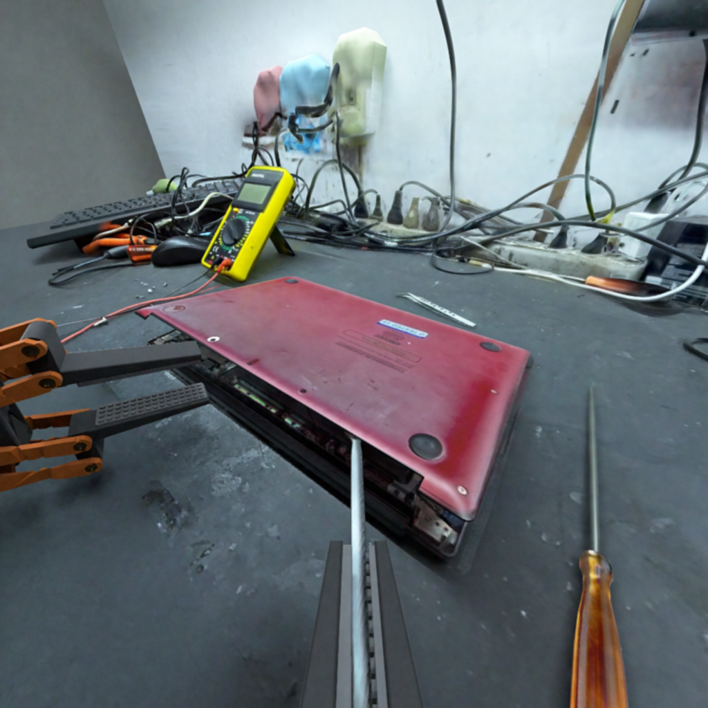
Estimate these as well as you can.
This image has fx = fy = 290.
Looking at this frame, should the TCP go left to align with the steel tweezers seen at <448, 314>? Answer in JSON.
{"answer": false}
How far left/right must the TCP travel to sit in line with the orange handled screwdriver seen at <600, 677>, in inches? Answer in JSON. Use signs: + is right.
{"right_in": 3.8}
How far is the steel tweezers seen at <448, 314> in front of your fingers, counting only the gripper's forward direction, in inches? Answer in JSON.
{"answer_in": 11.3}
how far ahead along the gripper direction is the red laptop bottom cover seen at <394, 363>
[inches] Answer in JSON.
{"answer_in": 5.9}
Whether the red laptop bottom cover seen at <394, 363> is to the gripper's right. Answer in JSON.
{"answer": true}
